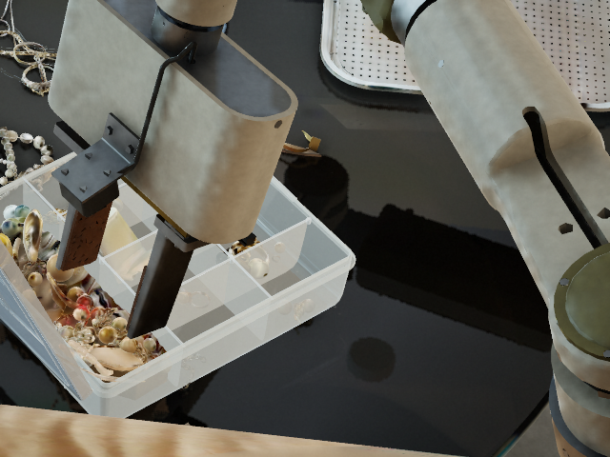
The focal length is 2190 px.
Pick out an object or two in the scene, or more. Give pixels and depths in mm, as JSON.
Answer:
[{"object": "clear organiser box lid", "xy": [30, 311], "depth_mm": 1170}]

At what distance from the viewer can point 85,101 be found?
1.18m

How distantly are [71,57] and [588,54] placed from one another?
52.7 centimetres

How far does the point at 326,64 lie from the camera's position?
1540 mm

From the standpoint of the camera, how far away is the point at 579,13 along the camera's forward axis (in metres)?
1.62

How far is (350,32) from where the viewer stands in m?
1.58

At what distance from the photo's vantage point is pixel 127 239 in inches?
54.85

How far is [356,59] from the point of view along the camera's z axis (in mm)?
1558

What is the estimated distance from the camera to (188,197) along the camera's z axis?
1137 mm

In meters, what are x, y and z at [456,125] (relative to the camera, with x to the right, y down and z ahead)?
(0.062, -0.042, 0.899)

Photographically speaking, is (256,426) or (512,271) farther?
(512,271)

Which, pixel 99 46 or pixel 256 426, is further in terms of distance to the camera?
pixel 256 426

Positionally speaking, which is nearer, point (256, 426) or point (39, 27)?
point (256, 426)

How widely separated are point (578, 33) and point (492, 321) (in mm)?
297

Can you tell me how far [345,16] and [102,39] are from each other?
0.46 metres

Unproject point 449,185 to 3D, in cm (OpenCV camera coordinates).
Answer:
(9.8, -2.9, 148.0)

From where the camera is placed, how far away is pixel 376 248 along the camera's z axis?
143.2 cm

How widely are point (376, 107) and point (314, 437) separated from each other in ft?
0.99
